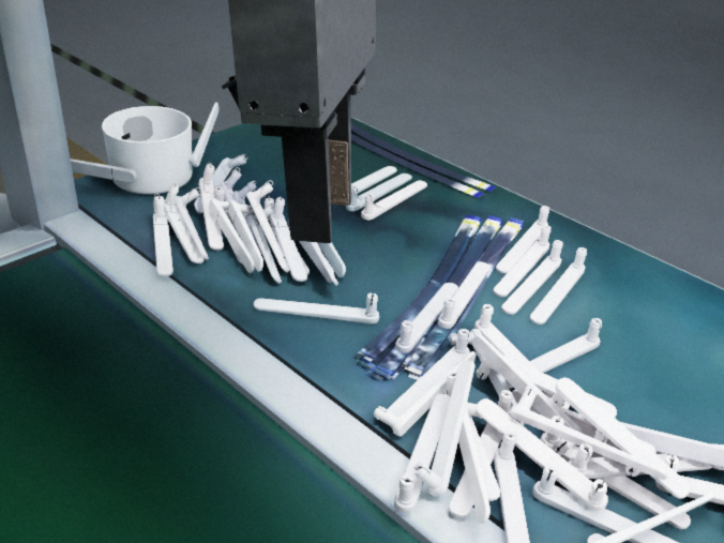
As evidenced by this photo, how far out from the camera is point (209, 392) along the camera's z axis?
0.561m

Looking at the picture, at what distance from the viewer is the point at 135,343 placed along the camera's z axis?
60.0 centimetres

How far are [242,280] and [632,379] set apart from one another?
331mm

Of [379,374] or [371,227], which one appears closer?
[379,374]

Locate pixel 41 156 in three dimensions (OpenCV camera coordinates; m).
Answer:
(-0.290, -0.104, 0.688)

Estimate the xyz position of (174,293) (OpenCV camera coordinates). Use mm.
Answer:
(-159, 19, 642)

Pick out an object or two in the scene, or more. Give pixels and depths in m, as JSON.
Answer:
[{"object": "white bar", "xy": [333, 312], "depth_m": 0.628}, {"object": "white stick", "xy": [241, 228], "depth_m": 0.696}]

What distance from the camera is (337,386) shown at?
22.23 inches

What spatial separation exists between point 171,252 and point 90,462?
24.1 centimetres

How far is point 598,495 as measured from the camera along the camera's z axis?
46.7 cm

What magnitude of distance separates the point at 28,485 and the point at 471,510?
28.2cm

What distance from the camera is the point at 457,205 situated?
0.801 metres

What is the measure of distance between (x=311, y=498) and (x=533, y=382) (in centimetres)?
18.5

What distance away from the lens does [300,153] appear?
0.447m

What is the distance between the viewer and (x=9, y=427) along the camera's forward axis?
519 millimetres

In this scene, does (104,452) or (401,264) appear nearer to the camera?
(104,452)

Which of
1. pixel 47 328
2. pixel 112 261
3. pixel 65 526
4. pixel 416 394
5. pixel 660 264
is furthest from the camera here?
pixel 660 264

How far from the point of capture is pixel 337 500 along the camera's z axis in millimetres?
489
